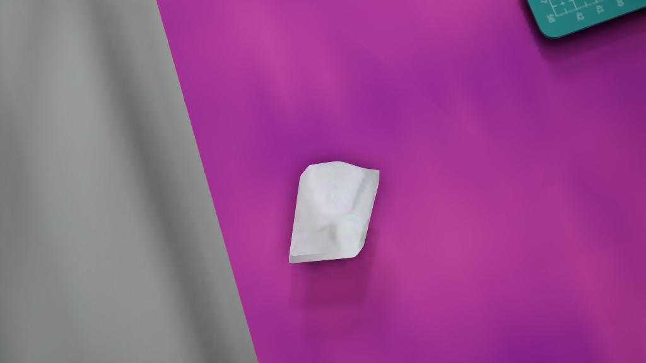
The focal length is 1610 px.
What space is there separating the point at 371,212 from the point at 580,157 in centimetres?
10.0

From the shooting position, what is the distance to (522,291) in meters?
0.705

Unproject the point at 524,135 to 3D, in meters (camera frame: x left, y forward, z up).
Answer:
(-0.091, 0.725, 0.021)

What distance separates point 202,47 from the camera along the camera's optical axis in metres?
0.738

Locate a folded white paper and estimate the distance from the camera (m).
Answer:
(332, 213), 0.697 m

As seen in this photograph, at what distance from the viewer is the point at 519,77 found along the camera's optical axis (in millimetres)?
733

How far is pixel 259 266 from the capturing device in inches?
27.88

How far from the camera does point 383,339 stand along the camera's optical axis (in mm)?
699

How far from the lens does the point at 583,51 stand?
736 mm

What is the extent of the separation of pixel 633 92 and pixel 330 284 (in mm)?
165

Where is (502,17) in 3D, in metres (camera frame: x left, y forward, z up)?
(-0.083, 0.741, 0.076)

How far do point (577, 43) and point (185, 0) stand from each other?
0.182 metres

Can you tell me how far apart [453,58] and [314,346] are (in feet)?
0.485

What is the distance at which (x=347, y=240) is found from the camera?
0.696 m

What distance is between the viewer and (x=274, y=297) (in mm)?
704

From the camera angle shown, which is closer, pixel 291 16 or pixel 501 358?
pixel 501 358
